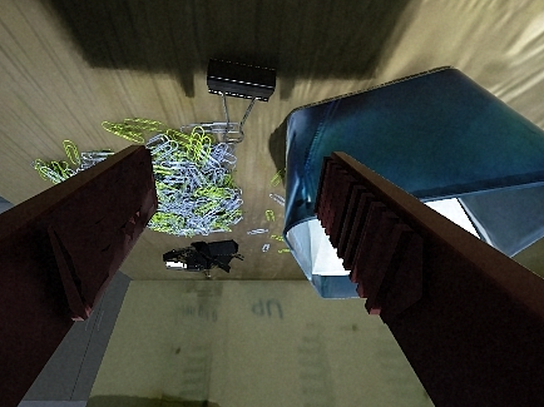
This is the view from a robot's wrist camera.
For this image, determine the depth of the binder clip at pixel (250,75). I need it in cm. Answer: 13.6 centimeters
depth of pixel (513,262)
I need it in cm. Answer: 3.4 centimeters
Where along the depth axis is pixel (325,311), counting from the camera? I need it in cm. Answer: 55.7 centimeters
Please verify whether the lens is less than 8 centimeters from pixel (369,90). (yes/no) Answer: no
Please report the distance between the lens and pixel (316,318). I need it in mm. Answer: 544 millimeters
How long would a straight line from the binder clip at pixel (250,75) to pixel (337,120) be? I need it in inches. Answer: 2.4 inches
